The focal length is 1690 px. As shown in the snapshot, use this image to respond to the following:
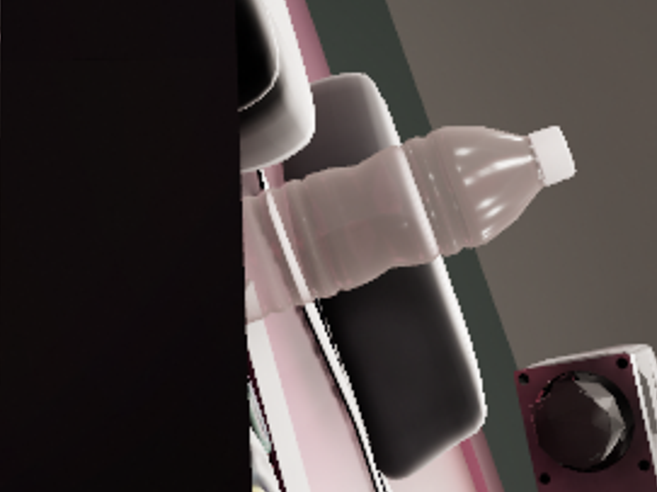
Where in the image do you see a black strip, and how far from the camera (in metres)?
(86, 122), 0.117 metres

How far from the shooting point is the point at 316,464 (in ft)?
3.858

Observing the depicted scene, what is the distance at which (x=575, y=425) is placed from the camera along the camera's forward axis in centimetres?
34.8

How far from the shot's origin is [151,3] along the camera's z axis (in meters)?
0.119

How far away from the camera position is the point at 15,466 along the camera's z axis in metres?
0.110

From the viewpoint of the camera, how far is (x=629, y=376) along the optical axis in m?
0.354

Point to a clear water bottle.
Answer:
[284, 238]

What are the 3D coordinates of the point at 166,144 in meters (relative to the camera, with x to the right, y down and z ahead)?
(-0.011, -0.007, 0.117)

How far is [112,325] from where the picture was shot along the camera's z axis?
11.3 cm

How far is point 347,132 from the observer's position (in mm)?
1754

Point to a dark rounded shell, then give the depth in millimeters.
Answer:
[403,403], 1581 millimeters

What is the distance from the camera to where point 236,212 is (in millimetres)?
116
